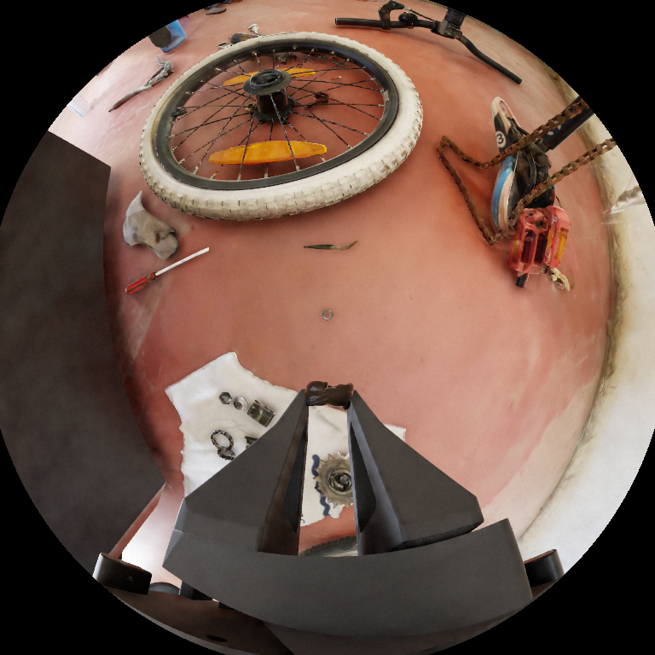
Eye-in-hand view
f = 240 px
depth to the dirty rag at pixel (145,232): 204 mm.
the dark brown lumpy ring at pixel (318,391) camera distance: 91 mm.
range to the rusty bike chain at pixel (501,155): 182 mm.
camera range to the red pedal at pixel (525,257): 222 mm.
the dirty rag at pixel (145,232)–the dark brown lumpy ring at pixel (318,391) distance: 276 mm.
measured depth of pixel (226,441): 264 mm.
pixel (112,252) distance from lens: 237 mm.
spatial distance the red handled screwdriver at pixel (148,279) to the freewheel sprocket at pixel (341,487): 354 mm.
